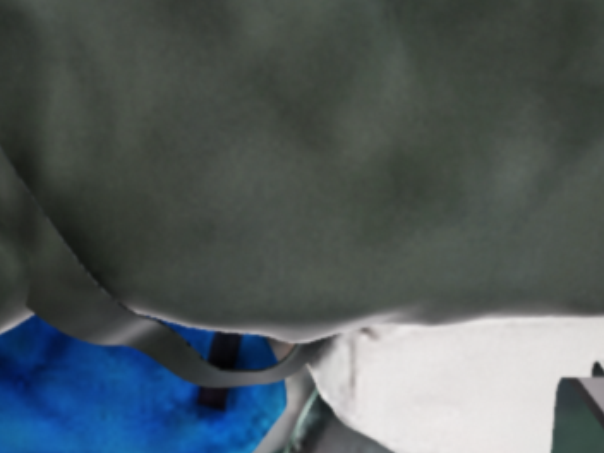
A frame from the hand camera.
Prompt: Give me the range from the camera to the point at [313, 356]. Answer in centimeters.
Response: 32.1 cm

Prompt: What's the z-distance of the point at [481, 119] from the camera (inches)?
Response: 10.2 in

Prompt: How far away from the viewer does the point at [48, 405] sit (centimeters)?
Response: 33.3 cm

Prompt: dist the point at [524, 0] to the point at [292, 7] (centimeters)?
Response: 6.1 cm

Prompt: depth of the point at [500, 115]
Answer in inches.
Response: 10.2 in

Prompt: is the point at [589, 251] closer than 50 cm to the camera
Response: Yes

